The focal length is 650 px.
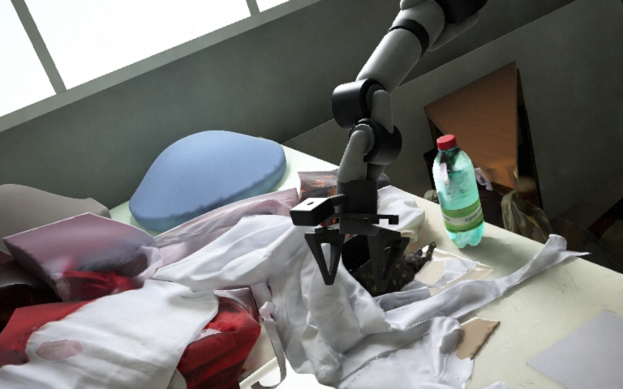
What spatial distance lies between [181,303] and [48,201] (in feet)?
2.391

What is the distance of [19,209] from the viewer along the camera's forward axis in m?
1.542

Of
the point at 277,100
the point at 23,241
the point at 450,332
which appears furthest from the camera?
the point at 277,100

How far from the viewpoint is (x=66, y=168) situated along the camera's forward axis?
1.796m

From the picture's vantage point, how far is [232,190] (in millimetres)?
1571

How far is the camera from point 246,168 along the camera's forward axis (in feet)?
5.298

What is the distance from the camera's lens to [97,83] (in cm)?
176.2

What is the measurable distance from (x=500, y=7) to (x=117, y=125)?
1.445 meters

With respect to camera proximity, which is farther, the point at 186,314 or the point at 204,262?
the point at 204,262

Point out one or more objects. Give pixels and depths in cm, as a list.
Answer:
- crumpled white cloth (316, 340): 95.4 cm
- green water bottle (466, 220): 110.9 cm

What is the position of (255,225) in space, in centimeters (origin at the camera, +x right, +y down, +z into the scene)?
(-9.6, 5.3, 110.9)

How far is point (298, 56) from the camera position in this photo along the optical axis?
204.7 cm

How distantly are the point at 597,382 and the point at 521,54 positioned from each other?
190.1 cm

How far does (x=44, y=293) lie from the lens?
1.201 metres

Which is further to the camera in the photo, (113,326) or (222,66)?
(222,66)

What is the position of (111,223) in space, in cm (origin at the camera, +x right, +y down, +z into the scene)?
(-43.1, 6.2, 139.7)

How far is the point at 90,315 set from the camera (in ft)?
3.295

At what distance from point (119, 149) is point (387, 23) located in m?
0.971
